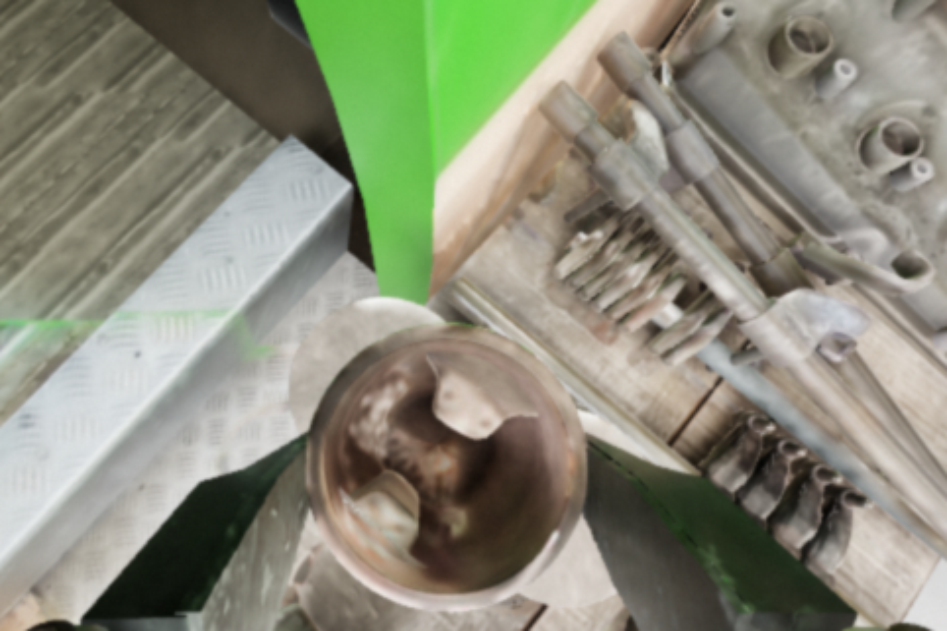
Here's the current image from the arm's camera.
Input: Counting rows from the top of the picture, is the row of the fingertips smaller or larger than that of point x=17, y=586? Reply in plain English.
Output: The row number is smaller for the fingertips.
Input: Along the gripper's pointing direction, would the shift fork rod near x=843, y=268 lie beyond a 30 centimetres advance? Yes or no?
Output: no
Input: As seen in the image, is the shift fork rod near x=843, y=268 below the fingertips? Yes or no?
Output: No.
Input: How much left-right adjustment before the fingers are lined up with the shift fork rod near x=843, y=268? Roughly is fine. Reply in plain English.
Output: Taken left-right from the claw, the shift fork rod near x=843, y=268 is located 19 centimetres right.
